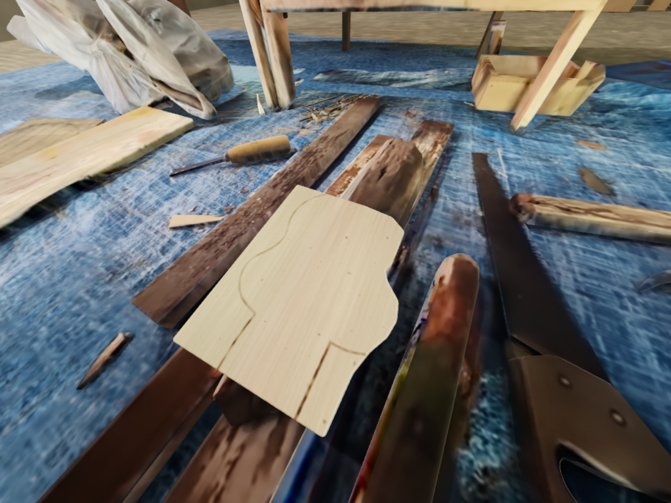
Depth check: is the large pale plank at (95,151) in front of the weathered wooden stick at (535,209) from the camera's point of view? (Y/N)
N
Kindly provide the distance between the long dark plank at (211,247) and the large pale plank at (95,151). I need it in inches. Digits only.
15.4
Depth estimate for the small wood chip at (94,369), please. I need it in inches. Digits only.
7.2
Can you tell me which is farther away, the spot at pixel (337,0) or the spot at pixel (370,184)?
spot at pixel (337,0)
Straight-line distance, the spot at pixel (370,184) to the small wood chip at (94,369)? I need it in inches. Digits only.
13.3
Is the long dark plank at (211,247) farther from the camera than the spot at pixel (531,327), or is it the other way around?
long dark plank at (211,247)
